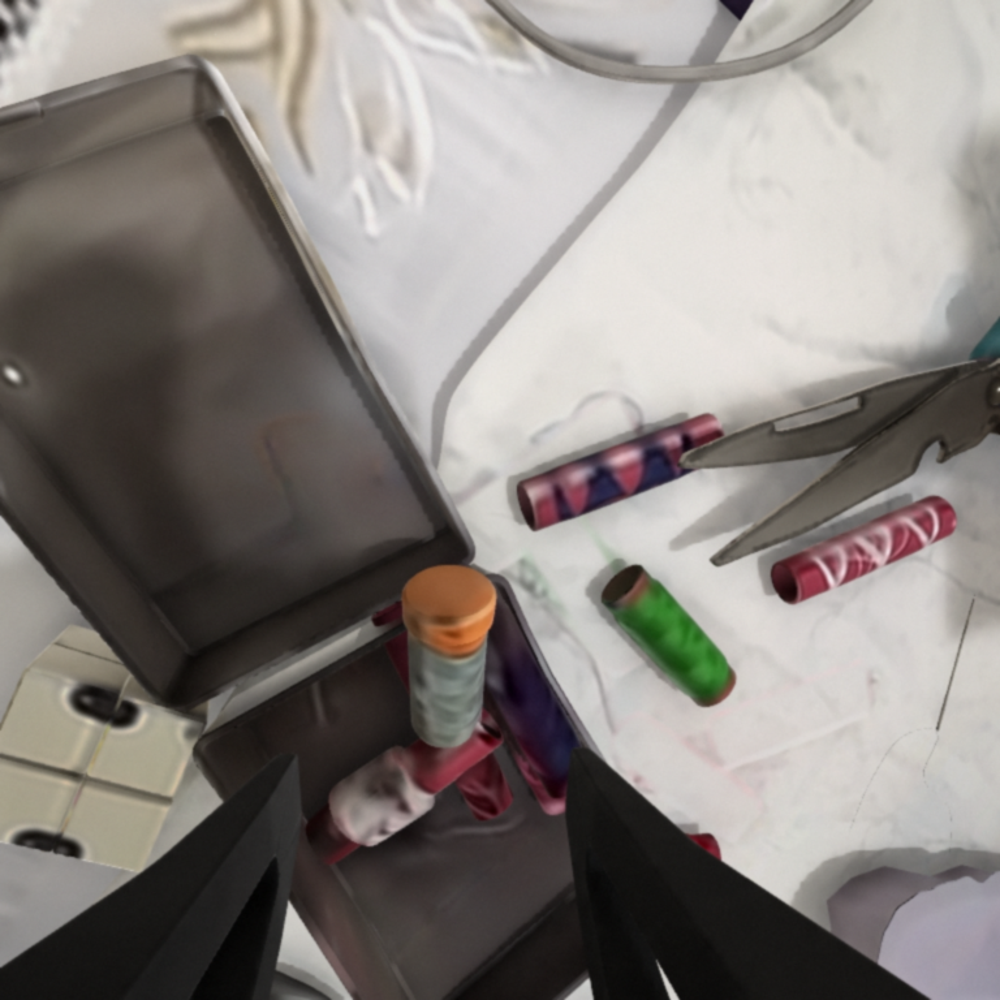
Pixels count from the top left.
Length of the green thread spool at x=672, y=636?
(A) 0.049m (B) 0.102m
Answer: A
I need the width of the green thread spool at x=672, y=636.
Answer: 0.017m.
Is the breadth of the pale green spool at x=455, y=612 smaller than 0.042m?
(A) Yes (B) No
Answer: A
